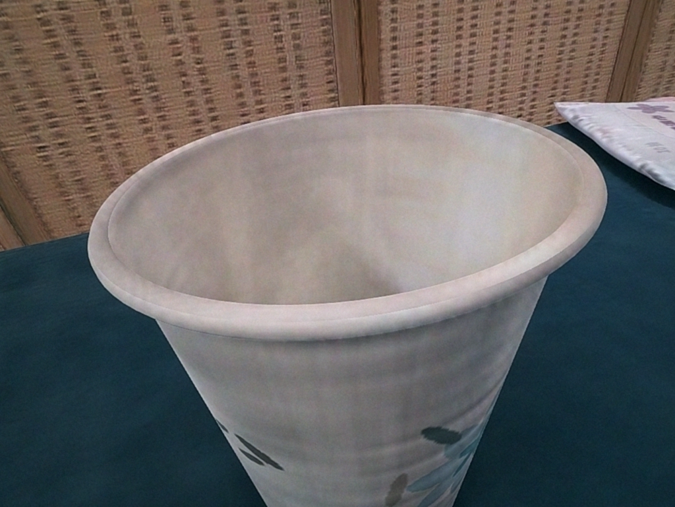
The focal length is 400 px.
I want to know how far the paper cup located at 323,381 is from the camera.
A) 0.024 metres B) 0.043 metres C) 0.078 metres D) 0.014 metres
B
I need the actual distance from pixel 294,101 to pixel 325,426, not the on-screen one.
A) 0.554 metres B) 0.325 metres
A
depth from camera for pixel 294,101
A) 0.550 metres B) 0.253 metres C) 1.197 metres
A
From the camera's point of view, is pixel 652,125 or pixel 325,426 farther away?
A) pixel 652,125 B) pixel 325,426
A
